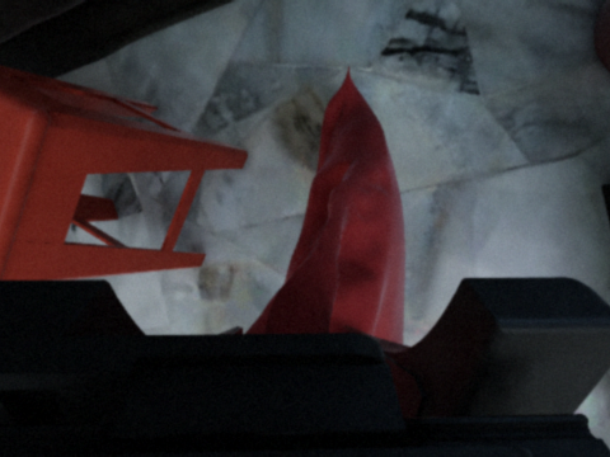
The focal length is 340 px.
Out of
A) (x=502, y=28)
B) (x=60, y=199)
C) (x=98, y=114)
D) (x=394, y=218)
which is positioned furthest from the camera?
(x=502, y=28)

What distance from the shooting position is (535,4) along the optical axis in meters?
0.631

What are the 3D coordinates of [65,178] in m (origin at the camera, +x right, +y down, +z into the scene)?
(-0.313, -0.066, 0.449)

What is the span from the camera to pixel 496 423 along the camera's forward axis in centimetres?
4.0

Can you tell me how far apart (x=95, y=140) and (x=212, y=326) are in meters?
0.549

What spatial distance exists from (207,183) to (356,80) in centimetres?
41.8

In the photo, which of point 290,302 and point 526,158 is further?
point 526,158

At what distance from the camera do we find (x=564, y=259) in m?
0.648

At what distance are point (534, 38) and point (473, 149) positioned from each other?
22.1 centimetres

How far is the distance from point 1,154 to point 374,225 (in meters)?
0.427

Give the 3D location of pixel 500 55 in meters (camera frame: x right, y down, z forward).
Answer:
(0.373, -0.332, 0.652)

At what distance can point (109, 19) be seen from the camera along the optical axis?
0.711 meters

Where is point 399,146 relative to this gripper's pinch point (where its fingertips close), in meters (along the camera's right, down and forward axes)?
(0.205, -0.220, 0.553)

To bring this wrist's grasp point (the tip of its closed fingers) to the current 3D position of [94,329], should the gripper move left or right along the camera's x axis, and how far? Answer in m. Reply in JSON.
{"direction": "left", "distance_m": 0.023}

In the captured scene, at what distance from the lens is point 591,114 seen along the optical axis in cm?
62.0

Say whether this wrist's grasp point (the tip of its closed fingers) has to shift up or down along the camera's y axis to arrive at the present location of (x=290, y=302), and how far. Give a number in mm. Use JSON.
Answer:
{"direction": "up", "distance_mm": 22}

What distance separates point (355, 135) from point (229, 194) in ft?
1.617

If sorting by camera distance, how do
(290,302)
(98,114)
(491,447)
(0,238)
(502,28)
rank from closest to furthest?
(491,447), (290,302), (0,238), (98,114), (502,28)

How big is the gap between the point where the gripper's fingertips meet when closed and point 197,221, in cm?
74.5

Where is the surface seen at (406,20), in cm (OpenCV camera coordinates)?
(20.5, -42.1, 69.2)

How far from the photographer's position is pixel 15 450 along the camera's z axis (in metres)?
0.038

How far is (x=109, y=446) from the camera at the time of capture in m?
0.038

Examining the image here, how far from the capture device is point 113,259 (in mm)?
590

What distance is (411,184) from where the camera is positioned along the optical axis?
28.05 inches

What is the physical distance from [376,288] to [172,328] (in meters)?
0.809

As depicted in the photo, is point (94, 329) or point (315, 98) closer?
point (94, 329)

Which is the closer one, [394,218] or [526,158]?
[394,218]
